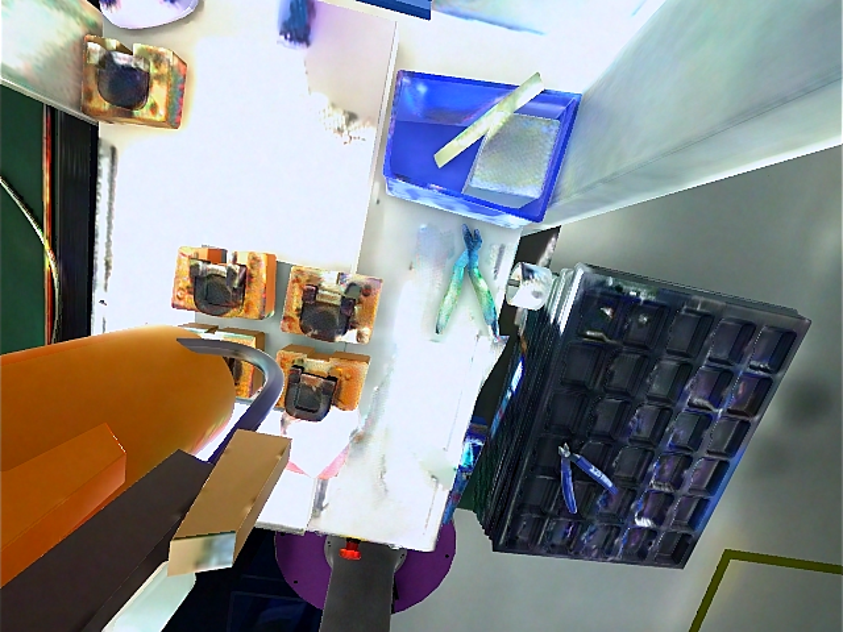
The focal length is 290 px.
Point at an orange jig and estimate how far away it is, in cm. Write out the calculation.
Position in the image: (311, 370)
Endpoints: (314, 422), (324, 354)
Span in pixels = √((324 − 314)² + (422 − 354)²) = 69 px
Physical span ≈ 6.7 cm
Depth = focal length × physical span / span in pixels = 290 × 6.7 / 69 = 28.2 cm
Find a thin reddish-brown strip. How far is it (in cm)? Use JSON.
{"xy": [46, 166], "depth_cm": 29.7}
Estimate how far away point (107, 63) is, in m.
0.274
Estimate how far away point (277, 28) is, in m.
0.268
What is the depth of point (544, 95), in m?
0.249
